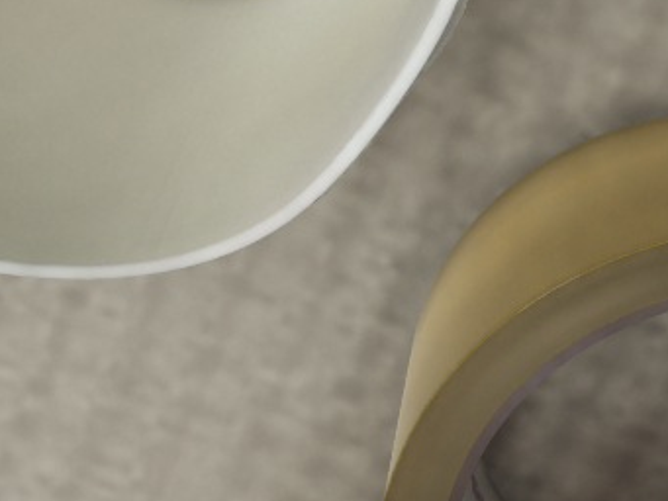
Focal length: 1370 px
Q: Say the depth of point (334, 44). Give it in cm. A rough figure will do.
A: 14
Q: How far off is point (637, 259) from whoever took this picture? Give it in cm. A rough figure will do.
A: 15
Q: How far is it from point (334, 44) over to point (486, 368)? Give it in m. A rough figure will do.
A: 0.04
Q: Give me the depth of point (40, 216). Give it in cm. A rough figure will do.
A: 13
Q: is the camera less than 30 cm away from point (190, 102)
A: Yep
